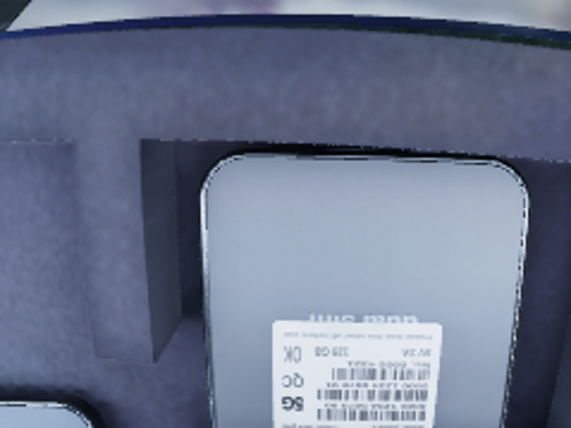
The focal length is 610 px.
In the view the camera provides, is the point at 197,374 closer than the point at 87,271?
No

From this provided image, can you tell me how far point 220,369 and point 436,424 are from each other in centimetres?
5.5

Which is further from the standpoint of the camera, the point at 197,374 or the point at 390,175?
the point at 197,374

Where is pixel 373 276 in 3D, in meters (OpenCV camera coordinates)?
(0.020, 0.014, 0.136)

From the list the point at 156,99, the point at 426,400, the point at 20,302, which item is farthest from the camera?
the point at 20,302

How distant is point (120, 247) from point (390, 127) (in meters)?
0.06

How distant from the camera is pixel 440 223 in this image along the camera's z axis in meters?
0.13

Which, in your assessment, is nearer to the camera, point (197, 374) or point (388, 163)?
point (388, 163)

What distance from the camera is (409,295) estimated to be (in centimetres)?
13.6

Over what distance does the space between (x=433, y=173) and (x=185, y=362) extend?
0.08 meters

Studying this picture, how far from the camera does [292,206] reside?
135 mm

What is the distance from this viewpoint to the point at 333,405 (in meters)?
0.14

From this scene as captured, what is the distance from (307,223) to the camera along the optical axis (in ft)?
0.44

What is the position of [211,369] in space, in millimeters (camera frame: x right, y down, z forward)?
(-18, 38, 144)

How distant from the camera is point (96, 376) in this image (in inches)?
6.42

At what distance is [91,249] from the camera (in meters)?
0.13

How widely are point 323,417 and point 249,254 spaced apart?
44mm

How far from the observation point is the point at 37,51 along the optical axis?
4.60 inches

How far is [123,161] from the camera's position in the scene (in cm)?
12.1

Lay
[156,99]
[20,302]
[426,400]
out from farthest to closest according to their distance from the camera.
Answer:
[20,302], [426,400], [156,99]

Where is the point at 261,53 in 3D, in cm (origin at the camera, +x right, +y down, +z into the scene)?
(-0.5, -3.1, 11.3)
